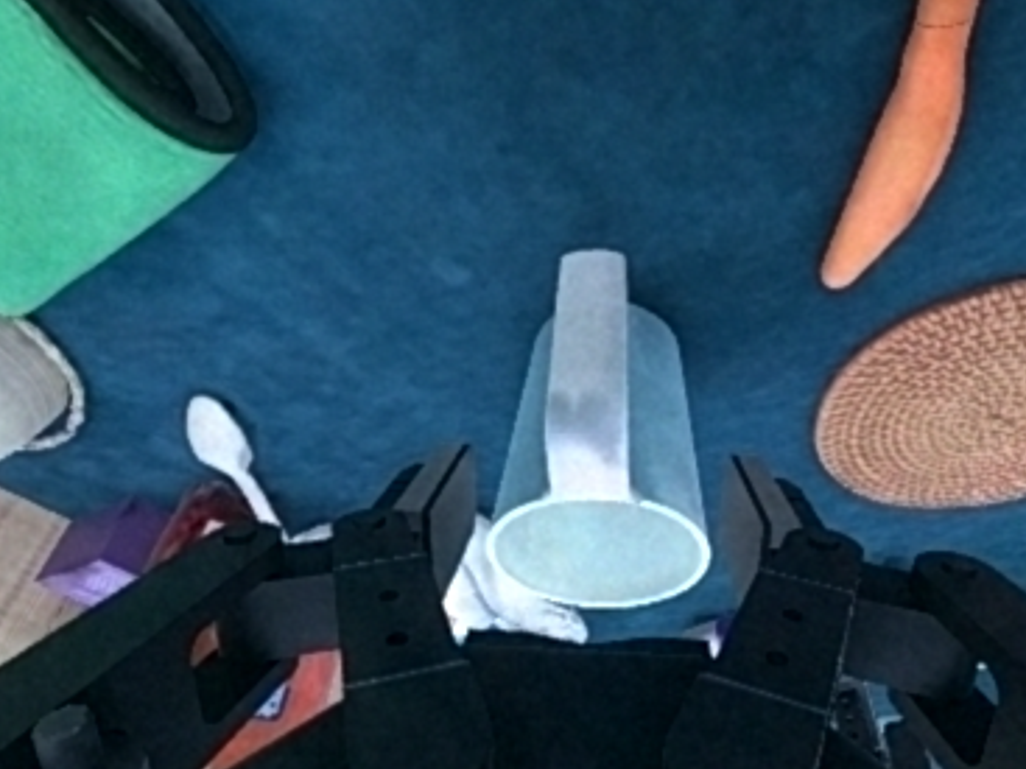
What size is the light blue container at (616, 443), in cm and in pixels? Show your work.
Actual size ~ 12.1 cm
Edge pixels: (584, 606), (654, 316)
Size in the image = sqrt((654 - 584)**2 + (606 - 316)**2) = 298 px
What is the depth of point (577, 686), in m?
0.077
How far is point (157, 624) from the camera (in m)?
0.084
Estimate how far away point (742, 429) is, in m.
0.345
